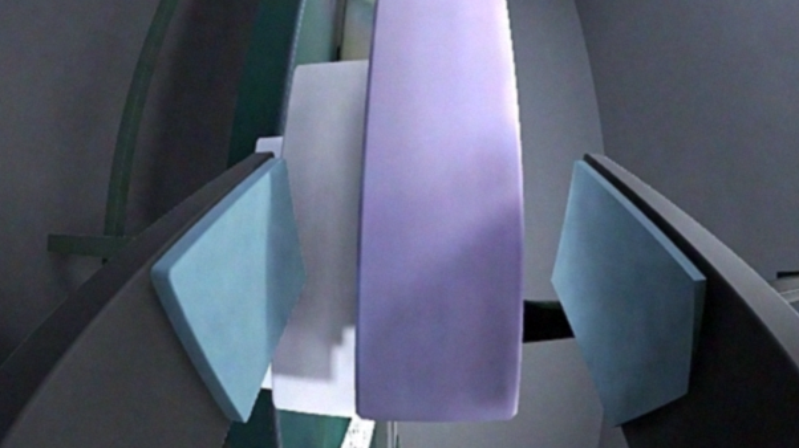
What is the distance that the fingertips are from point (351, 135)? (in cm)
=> 4.3 cm
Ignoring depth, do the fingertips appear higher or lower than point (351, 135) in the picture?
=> lower
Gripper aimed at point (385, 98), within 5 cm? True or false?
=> true
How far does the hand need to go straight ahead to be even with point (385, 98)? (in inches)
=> 0.3 in
